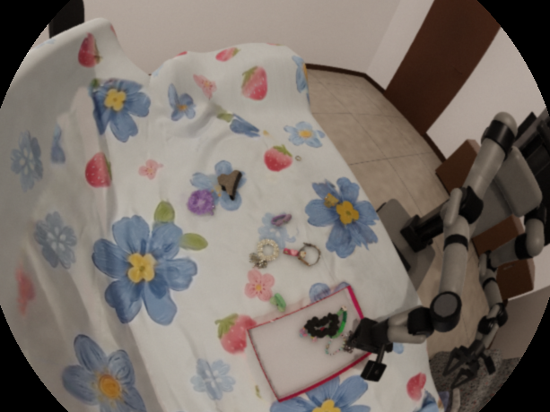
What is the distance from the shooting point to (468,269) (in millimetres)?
1143

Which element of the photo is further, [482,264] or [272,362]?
[482,264]

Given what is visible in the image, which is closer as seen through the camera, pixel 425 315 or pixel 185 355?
pixel 425 315

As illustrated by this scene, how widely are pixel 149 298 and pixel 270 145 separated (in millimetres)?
610

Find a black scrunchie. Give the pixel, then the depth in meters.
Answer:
(313, 323), 0.412 meters

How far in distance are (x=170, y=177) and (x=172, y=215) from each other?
134 millimetres

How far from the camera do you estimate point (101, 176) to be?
1.295 feet

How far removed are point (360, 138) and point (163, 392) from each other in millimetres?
1909

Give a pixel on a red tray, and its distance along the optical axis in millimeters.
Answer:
(299, 371), 375 millimeters

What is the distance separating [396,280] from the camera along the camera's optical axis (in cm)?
49.9

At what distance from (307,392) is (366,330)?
231mm

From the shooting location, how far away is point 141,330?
1.025 feet

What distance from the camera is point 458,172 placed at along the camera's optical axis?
131.9 centimetres

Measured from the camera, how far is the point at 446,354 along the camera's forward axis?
0.640m

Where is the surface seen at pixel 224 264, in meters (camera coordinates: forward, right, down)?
(0.465, -0.123, 0.144)

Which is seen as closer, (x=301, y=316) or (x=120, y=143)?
(x=301, y=316)

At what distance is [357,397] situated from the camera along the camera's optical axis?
0.339 meters

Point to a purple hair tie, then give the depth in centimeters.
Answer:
(198, 204), 52.4 centimeters

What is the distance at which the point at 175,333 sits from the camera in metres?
0.345

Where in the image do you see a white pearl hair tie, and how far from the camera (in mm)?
(271, 257), 502 mm

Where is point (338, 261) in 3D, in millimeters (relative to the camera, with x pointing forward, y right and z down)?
(530, 180, 158)
